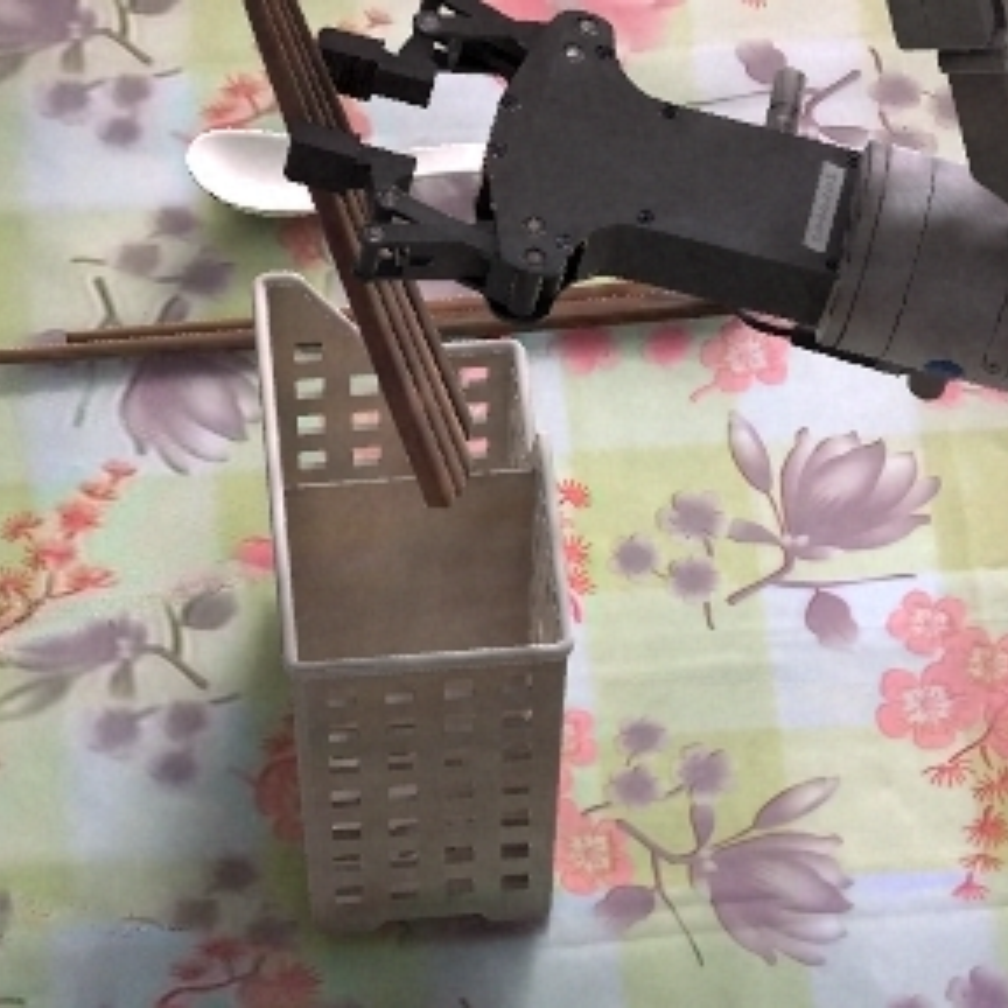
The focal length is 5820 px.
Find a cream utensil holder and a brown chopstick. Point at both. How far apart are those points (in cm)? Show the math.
Cream utensil holder: at (477, 593), depth ≈ 182.3 cm
Brown chopstick: at (372, 337), depth ≈ 162.9 cm
Gap across the image ≈ 8.0 cm
Depth gap = 182.3 − 162.9 = 19.4 cm
Total distance = √(gap across the image² + depth gap²) = √(8.0² + 19.4²) = 21.0 cm
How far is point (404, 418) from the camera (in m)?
1.661
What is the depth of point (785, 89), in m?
1.588
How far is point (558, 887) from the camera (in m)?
1.853
